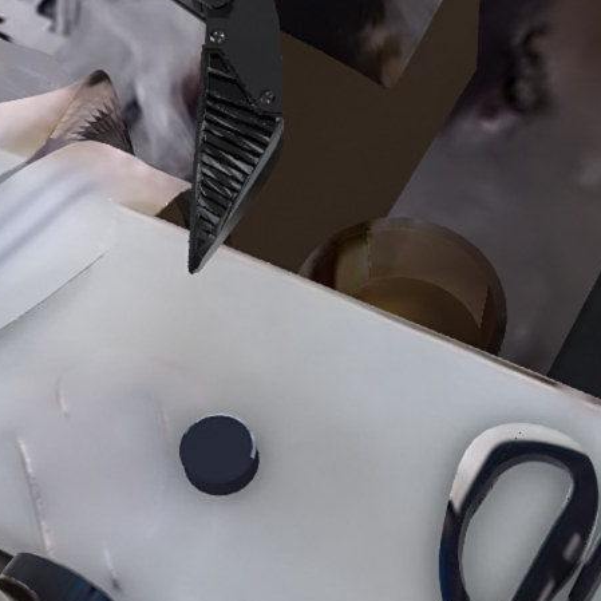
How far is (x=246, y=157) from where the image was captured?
47.3cm

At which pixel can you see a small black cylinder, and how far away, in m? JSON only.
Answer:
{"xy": [204, 449], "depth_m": 0.506}

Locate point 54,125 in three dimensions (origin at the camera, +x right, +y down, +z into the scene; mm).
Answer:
(-94, -67, 588)

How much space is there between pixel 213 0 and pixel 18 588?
0.190 m

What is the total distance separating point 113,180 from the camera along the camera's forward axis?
1.917 feet

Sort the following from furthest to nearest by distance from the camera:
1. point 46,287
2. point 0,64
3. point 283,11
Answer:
1. point 283,11
2. point 0,64
3. point 46,287

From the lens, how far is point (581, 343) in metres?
1.106

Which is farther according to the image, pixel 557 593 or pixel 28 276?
pixel 28 276

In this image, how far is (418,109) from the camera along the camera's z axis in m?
1.464

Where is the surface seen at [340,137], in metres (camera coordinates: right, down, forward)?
(0.034, -0.138, 1.291)

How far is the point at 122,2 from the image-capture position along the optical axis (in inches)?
33.67

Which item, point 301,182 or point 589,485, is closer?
point 589,485

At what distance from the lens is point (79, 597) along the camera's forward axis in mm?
425

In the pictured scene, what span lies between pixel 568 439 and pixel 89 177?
0.209 meters

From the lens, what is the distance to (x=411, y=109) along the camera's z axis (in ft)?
4.739

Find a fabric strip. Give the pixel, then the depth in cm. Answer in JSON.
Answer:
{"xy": [68, 114], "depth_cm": 64.1}

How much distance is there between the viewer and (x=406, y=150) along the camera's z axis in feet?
4.866

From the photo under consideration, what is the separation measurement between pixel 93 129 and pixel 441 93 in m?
0.883

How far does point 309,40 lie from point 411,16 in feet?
0.397
